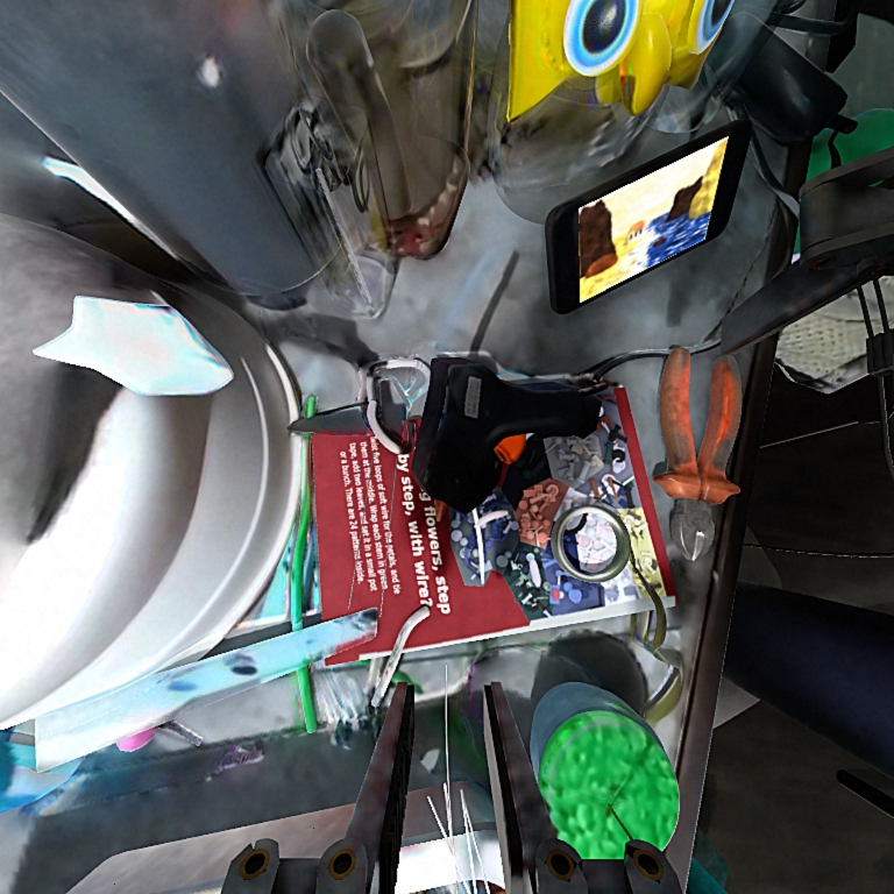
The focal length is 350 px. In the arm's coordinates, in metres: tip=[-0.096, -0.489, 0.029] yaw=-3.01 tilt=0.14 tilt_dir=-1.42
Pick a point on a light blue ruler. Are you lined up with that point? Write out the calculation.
Light blue ruler: pixel (62, 747)
Where the gripper would land: (448, 633)
Error right in the image ~ -0.236 m
Error up in the image ~ -0.060 m
Image right, in the arm's axes = (cos(yaw), sin(yaw)) = (cos(-3.01), sin(-3.01)) = (-0.991, -0.131)
Image up, in the arm's axes = (-sin(yaw), cos(yaw)) = (0.131, -0.991)
Move = error right * image right + error up * image up = -0.236 * (-0.991, -0.131) + (-0.060) * (0.131, -0.991) = (0.226, 0.090) m
Target = tip + move = (-0.096, -0.489) + (0.226, 0.090) = (0.130, -0.399) m
Length of the move = sqrt(0.226**2 + 0.090**2) = 0.243 m
Lined up (within 0.02 m)? 0.243 >= 0.02, so no
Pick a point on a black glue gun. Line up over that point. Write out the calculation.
Black glue gun: pixel (449, 453)
Where the gripper would land: (448, 633)
Error right in the image ~ 0.001 m
Error up in the image ~ 0.120 m
Image right, in the arm's axes = (cos(yaw), sin(yaw)) = (cos(-3.01), sin(-3.01)) = (-0.991, -0.131)
Image up, in the arm's axes = (-sin(yaw), cos(yaw)) = (0.131, -0.991)
Move = error right * image right + error up * image up = 0.001 * (-0.991, -0.131) + 0.120 * (0.131, -0.991) = (0.015, -0.119) m
Target = tip + move = (-0.096, -0.489) + (0.015, -0.119) = (-0.081, -0.608) m
Length of the move = sqrt(0.015**2 + (-0.119)**2) = 0.120 m
Lined up to begin with (within 0.02 m)? 0.120 >= 0.02, so no
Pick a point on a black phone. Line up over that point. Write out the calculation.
Black phone: pixel (694, 192)
Where the gripper would land: (448, 633)
Error right in the image ~ 0.182 m
Error up in the image ~ 0.313 m
Image right, in the arm's axes = (cos(yaw), sin(yaw)) = (cos(-3.01), sin(-3.01)) = (-0.991, -0.131)
Image up, in the arm's axes = (-sin(yaw), cos(yaw)) = (0.131, -0.991)
Move = error right * image right + error up * image up = 0.182 * (-0.991, -0.131) + 0.313 * (0.131, -0.991) = (-0.139, -0.334) m
Target = tip + move = (-0.096, -0.489) + (-0.139, -0.334) = (-0.235, -0.823) m
Length of the move = sqrt((-0.139)**2 + (-0.334)**2) = 0.362 m
Lined up to begin with (within 0.02 m)? 0.362 >= 0.02, so no
